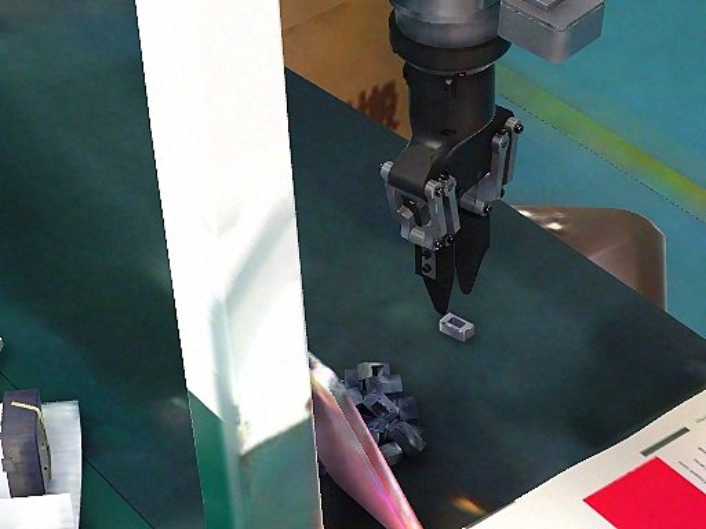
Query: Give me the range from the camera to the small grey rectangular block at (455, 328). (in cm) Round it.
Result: roughly 125cm
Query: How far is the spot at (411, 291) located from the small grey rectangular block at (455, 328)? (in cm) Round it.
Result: roughly 6cm
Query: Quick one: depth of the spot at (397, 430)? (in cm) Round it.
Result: roughly 116cm
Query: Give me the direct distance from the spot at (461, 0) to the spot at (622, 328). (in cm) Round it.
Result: roughly 28cm
